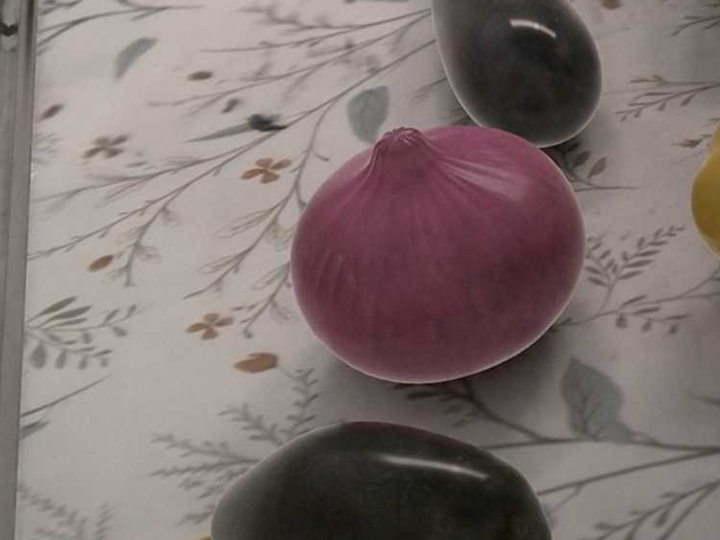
Tell me if the purple onion seen at (491,232) is wider than 3.7cm. Answer yes or no.
=> yes
What's the z-distance of the purple onion seen at (491,232) from the camera?
=> Seen from the camera, the purple onion seen at (491,232) lies at a depth of 74.3cm.
